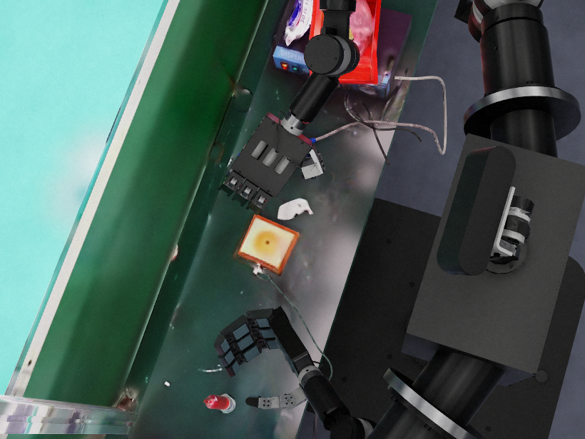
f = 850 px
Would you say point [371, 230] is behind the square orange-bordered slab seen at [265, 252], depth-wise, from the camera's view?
yes
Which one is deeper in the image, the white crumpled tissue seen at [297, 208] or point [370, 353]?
point [370, 353]
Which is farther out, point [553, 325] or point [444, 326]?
point [553, 325]
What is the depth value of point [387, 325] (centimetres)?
210 centimeters
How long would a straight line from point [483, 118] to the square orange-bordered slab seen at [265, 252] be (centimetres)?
67 centimeters
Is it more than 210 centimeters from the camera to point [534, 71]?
no
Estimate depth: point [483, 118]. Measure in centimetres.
123 centimeters
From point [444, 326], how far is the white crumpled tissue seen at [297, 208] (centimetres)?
74 centimeters
